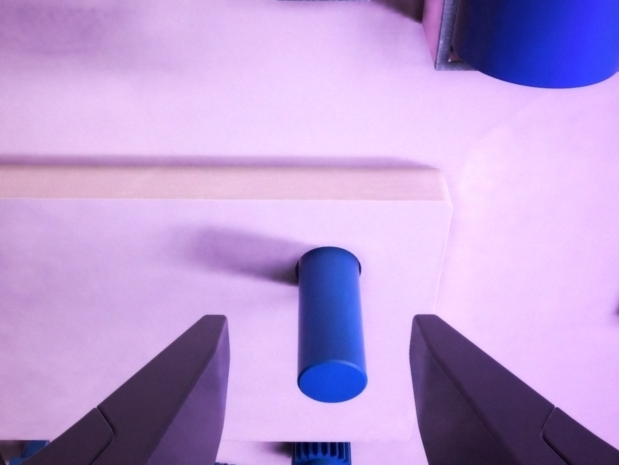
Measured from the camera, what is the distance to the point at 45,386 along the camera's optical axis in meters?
0.217

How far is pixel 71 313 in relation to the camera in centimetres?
19.5

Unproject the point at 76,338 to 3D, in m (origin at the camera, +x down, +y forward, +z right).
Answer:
(0.031, 0.202, -0.068)

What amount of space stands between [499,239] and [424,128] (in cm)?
4.4

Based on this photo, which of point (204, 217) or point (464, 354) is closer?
point (464, 354)

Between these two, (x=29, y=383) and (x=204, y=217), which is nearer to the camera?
(x=204, y=217)

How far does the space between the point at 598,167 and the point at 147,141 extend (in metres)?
0.115

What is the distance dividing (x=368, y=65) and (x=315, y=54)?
0.041 feet

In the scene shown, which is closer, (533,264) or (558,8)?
(558,8)

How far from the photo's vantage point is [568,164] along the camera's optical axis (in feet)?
0.584

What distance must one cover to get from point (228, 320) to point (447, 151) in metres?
0.076

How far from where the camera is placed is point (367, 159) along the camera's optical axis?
0.580 feet

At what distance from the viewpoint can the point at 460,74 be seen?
16.1cm

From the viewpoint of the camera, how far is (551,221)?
0.191 meters

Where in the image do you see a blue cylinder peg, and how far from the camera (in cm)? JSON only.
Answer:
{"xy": [339, 283], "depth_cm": 17.0}

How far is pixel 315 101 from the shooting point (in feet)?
0.544

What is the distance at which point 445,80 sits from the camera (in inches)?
6.38

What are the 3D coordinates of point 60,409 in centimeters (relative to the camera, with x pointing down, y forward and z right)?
(5.7, 22.5, -8.1)
